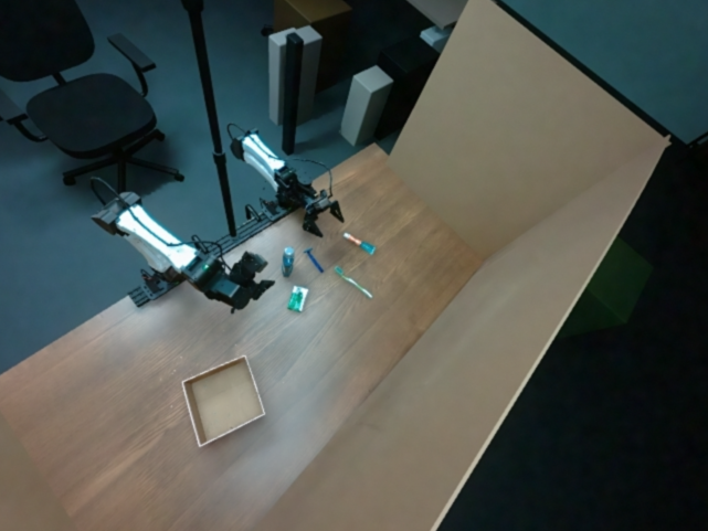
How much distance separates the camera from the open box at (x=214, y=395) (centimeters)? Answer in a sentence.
The open box at (x=214, y=395) is at a depth of 104.1 cm.
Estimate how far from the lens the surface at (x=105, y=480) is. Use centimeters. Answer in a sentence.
Seen from the camera, the surface at (x=105, y=480) lies at a depth of 90.8 cm.
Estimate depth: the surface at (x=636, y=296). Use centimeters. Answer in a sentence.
Measured from the camera, the surface at (x=636, y=296) is 175.6 cm away.
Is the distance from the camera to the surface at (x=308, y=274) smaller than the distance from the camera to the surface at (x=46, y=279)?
Yes.
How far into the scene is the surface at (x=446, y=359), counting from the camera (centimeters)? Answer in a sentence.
From the lens, the surface at (x=446, y=359) is about 79.9 cm away.
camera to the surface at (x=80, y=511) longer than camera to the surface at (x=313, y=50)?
No.
